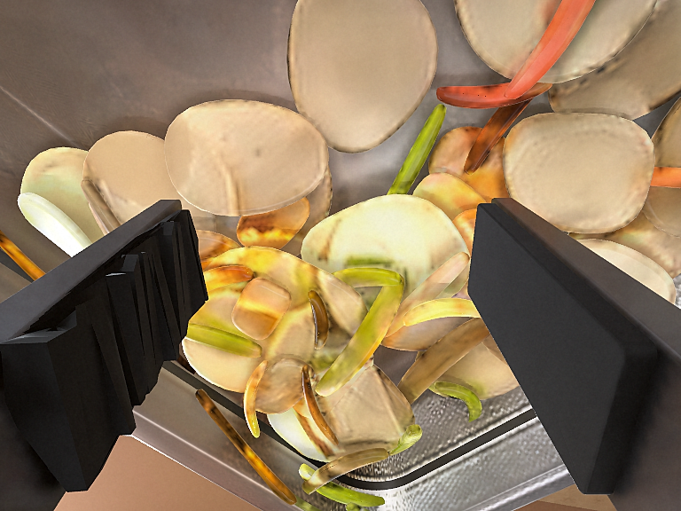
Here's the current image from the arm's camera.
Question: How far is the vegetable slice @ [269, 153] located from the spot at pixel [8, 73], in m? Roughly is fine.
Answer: roughly 0.08 m

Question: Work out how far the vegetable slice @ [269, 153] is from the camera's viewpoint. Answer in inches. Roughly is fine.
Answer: roughly 5 in

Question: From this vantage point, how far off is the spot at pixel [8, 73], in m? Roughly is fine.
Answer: roughly 0.14 m

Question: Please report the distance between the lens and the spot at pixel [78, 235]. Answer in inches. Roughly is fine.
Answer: roughly 6 in

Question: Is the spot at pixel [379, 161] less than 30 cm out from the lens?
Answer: yes

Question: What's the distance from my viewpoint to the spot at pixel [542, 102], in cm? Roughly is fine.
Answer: roughly 13 cm

